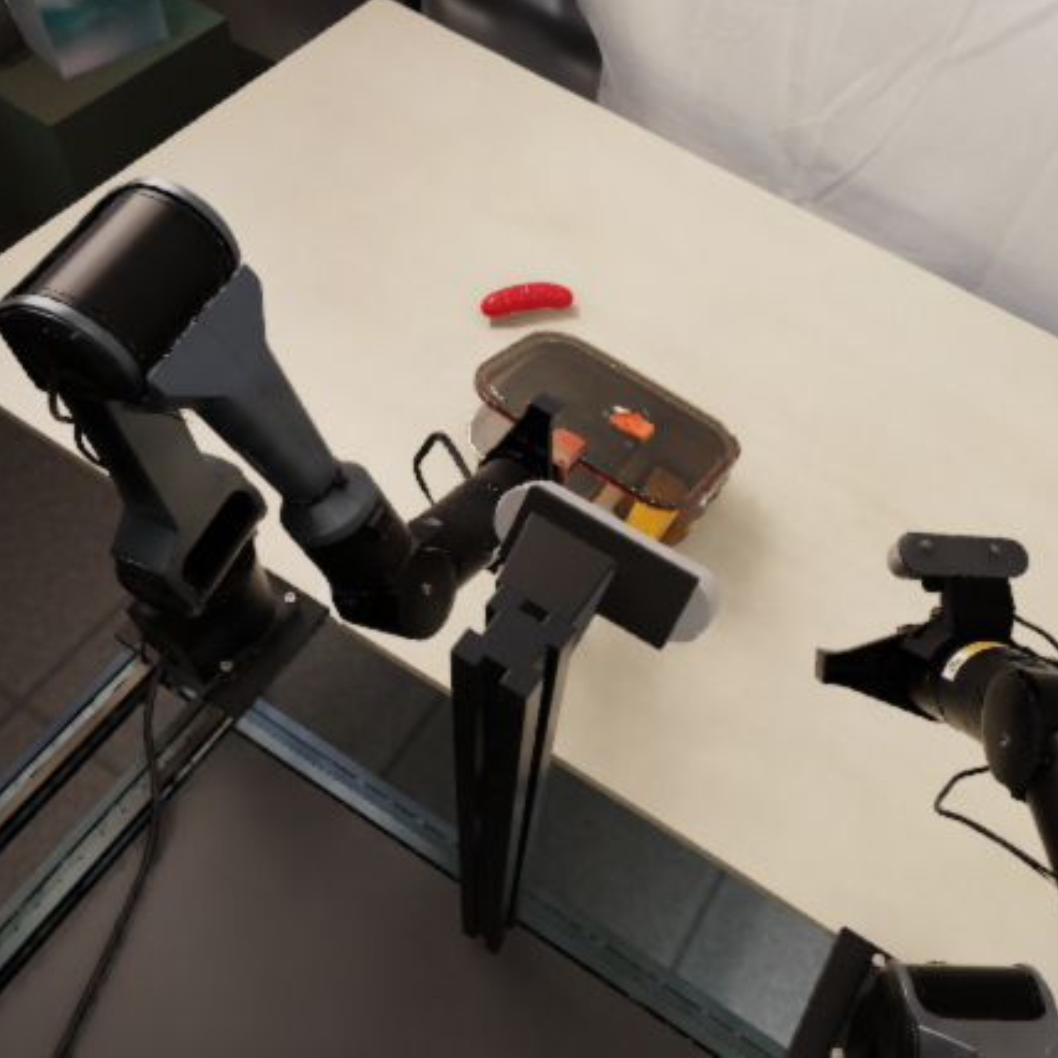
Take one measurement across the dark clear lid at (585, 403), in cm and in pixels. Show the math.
Physical span ≈ 22.8 cm
Edge pixels: (500, 350), (716, 485)
Apparent span = sqrt((716 - 500)^2 + (485 - 350)^2) = 255 px
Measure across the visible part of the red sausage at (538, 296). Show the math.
Physical span ≈ 9.4 cm
Edge pixels: (481, 303), (572, 292)
Apparent span = sqrt((572 - 481)^2 + (303 - 292)^2) = 92 px
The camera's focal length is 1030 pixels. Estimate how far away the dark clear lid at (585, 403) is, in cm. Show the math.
Distance from the camera = focal length * physical span / apparent span = 1030 * 22.8 / 255 = 92.1 cm
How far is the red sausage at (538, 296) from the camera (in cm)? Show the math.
Distance from the camera = focal length * physical span / apparent span = 1030 * 9.4 / 92 = 105.2 cm
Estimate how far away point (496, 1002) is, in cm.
73.6
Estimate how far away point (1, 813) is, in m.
0.74
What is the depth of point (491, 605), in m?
0.34
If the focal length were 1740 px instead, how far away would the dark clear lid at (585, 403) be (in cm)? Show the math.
Distance from the camera = focal length * physical span / apparent span = 1740 * 22.8 / 255 = 155.6 cm
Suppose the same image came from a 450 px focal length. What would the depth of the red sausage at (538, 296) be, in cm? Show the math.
Distance from the camera = focal length * physical span / apparent span = 450 * 9.4 / 92 = 46.0 cm
